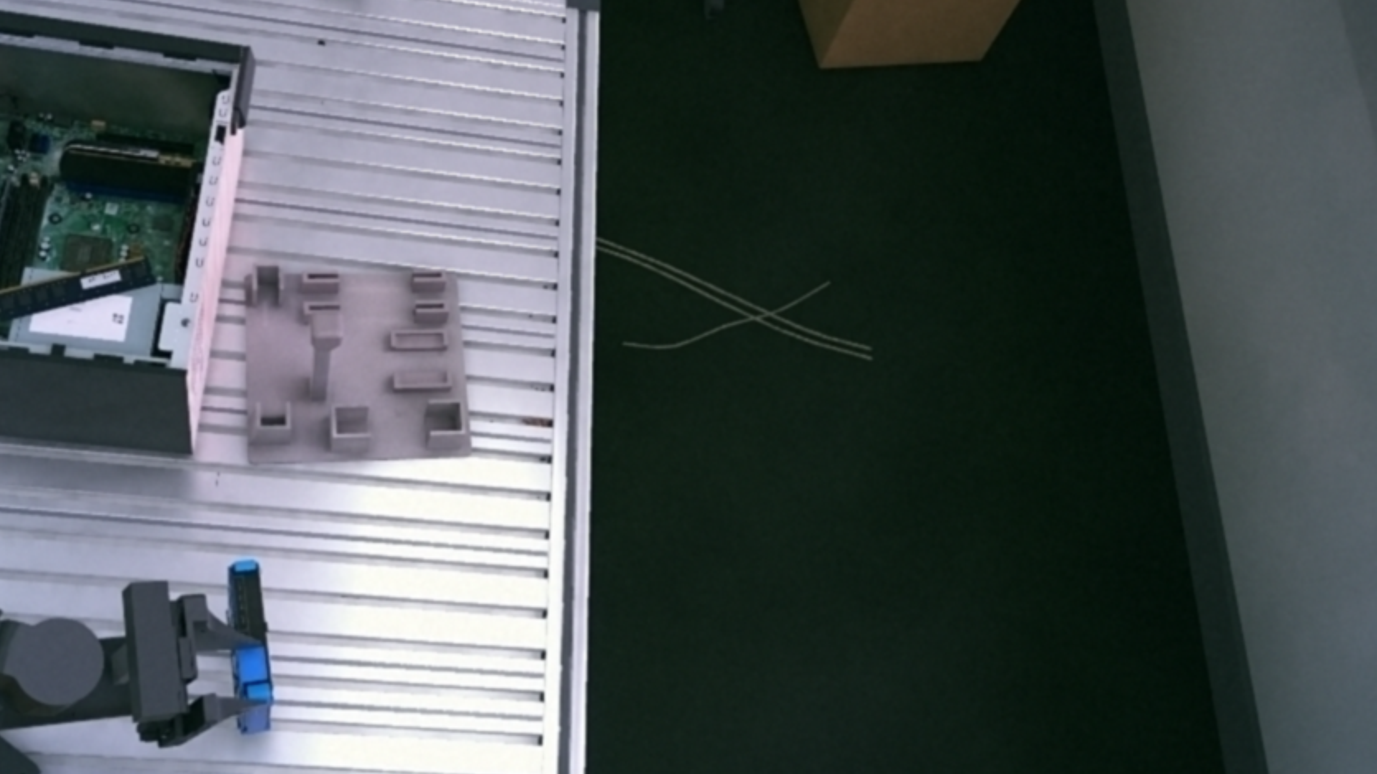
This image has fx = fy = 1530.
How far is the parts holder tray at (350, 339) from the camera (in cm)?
151.6
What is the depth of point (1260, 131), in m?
2.491
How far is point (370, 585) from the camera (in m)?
1.439
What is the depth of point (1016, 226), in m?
2.802
